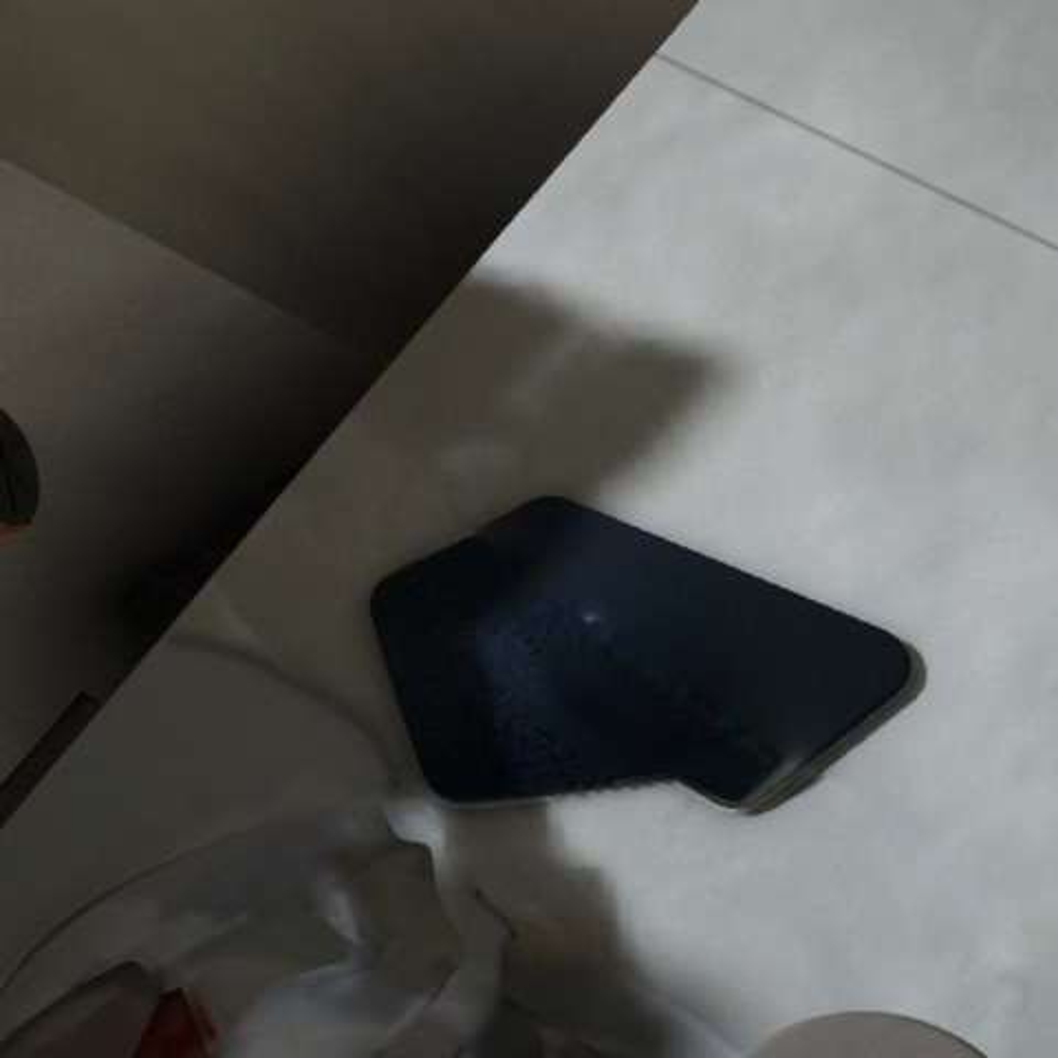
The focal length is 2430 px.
| the dark blue slab at (558, 629) len | 0.28 m |
